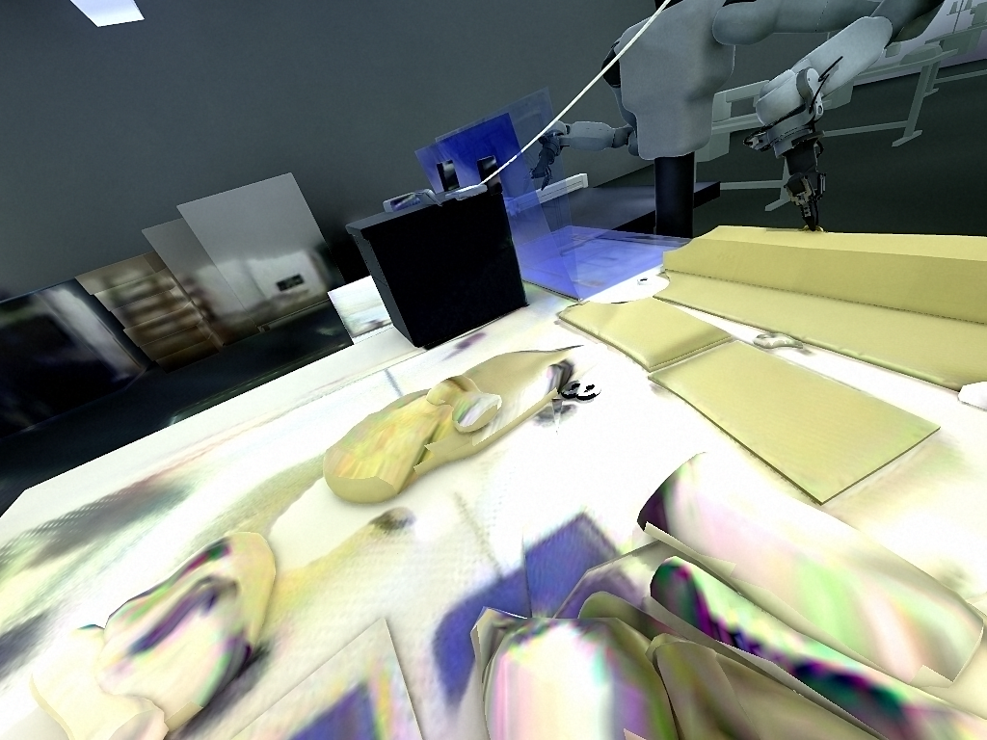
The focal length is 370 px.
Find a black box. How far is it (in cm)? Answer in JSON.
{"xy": [424, 240], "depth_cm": 95.6}
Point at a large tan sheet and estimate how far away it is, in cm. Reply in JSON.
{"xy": [948, 276], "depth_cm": 61.4}
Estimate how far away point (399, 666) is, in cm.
40.6
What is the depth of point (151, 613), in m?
0.482
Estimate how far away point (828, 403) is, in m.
0.536
